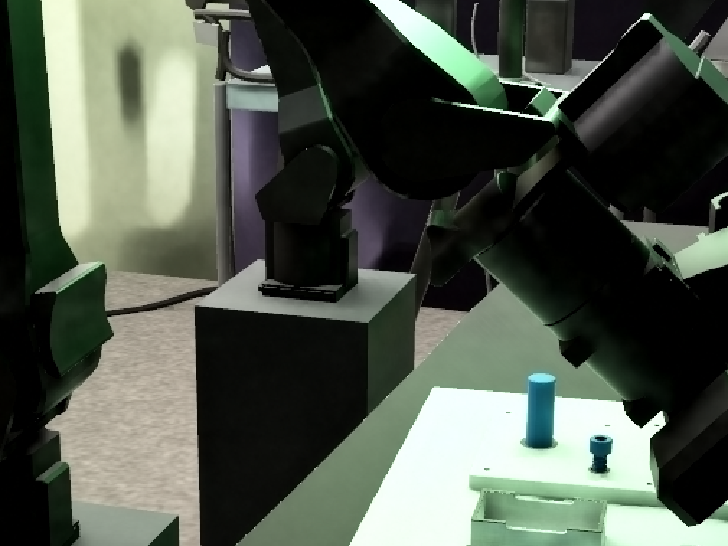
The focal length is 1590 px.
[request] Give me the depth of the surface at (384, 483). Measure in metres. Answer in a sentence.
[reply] It's about 0.89 meters away.
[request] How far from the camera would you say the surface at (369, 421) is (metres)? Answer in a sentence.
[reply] I'd say 0.99 meters.
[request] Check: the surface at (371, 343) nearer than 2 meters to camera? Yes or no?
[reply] Yes
